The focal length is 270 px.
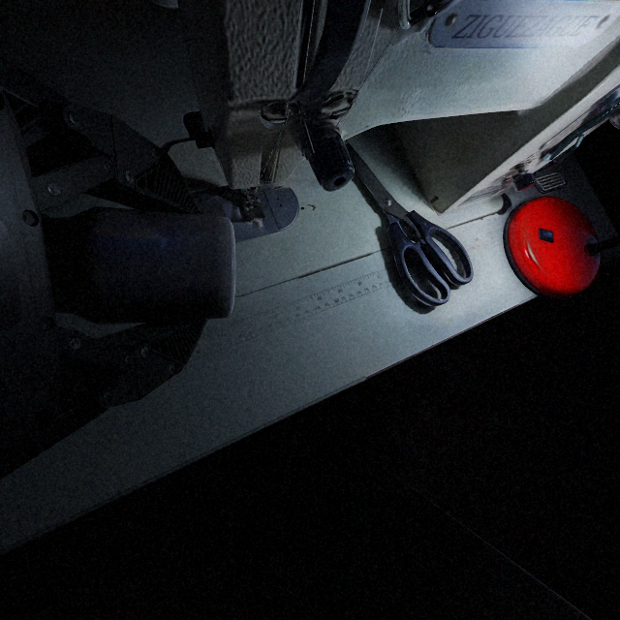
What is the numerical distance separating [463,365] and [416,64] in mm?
1276

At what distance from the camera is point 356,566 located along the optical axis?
0.811ft

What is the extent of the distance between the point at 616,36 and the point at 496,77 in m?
0.076

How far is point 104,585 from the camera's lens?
769 mm

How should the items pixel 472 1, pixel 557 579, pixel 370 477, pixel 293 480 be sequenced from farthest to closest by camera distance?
pixel 557 579 → pixel 293 480 → pixel 370 477 → pixel 472 1

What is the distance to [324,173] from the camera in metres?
0.151

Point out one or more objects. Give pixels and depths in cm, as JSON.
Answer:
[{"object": "red desk lamp", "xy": [545, 267], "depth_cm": 33.1}, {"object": "container", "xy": [124, 248], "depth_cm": 12.9}, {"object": "dark handled scissors", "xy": [394, 232], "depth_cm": 30.3}, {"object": "black ribbed cylinder", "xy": [324, 162], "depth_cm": 14.9}]

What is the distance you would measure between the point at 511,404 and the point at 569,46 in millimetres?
1413

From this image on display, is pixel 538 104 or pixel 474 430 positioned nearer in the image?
pixel 538 104

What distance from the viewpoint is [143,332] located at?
13.6 centimetres

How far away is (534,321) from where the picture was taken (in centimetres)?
132.8

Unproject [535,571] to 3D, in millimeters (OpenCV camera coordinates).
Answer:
(908, 1052, 1075)

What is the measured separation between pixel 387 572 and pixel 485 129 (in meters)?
0.410

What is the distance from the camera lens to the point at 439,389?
1.135 m

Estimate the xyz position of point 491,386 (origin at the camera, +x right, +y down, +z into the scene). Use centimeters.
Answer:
(81.6, 34.1, 119.8)

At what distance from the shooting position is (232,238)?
0.153 m

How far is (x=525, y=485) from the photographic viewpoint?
1140 millimetres

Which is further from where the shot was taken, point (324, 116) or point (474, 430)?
point (474, 430)
